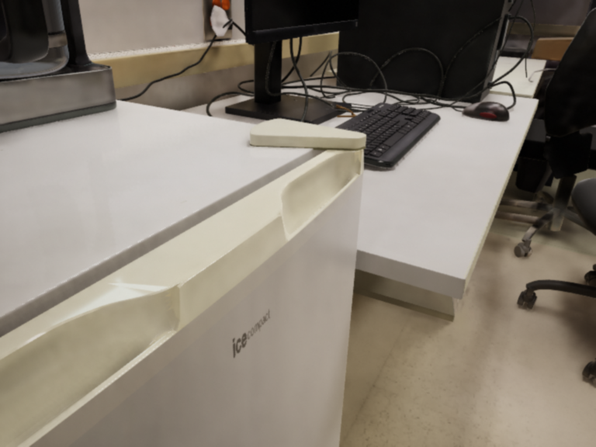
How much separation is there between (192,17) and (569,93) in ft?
4.070

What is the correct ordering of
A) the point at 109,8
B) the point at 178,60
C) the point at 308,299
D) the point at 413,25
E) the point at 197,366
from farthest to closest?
the point at 413,25, the point at 178,60, the point at 109,8, the point at 308,299, the point at 197,366

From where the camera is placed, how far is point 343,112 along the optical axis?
1.181 metres

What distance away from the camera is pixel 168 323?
0.770ft

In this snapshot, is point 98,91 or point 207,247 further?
point 98,91

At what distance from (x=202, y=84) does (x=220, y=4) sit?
212mm

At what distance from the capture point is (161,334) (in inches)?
9.12

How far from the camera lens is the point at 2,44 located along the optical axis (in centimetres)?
41.7

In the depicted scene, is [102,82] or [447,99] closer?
[102,82]

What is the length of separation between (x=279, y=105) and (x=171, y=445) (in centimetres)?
101.2

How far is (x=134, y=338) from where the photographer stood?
0.227 m

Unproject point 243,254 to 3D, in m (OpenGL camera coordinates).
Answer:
(-0.033, -0.018, -0.278)

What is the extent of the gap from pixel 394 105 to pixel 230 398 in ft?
3.238

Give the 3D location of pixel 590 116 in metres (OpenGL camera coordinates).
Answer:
(0.974, 0.358, -1.553)

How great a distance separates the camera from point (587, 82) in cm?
151.9

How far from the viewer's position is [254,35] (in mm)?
858

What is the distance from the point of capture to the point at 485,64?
131.5cm
